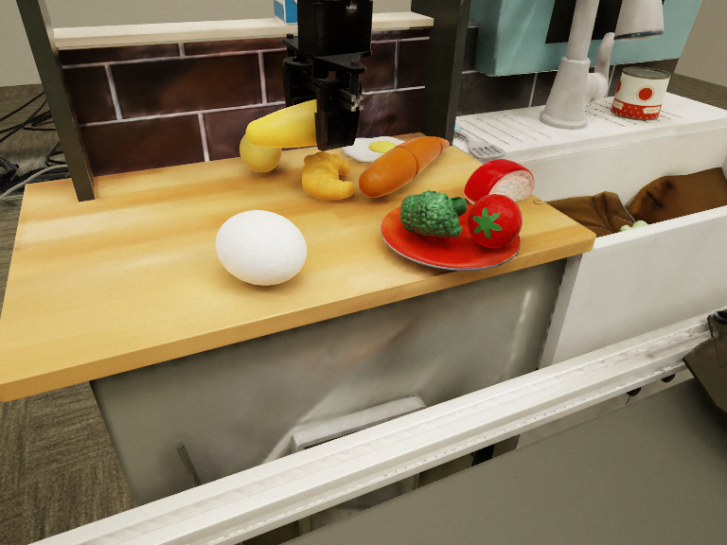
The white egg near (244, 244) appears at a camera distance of 29.0 cm.
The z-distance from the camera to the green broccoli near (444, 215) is 33.2 cm.
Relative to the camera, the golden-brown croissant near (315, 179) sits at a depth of 40.7 cm.
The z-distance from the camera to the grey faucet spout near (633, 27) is 45.9 cm.
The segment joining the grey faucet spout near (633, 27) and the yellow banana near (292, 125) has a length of 31.6 cm.
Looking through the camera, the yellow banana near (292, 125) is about 37.8 cm away.
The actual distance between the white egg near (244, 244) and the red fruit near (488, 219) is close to 14.9 cm.
